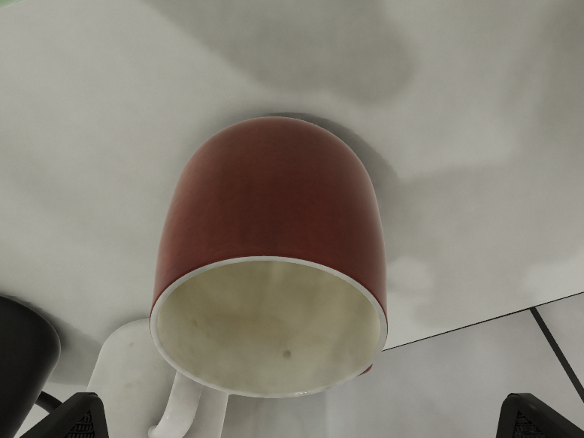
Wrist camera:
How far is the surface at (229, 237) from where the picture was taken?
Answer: 0.11 m
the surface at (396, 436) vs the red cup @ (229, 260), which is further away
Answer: The surface at (396, 436)
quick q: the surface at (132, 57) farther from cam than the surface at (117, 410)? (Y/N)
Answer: N
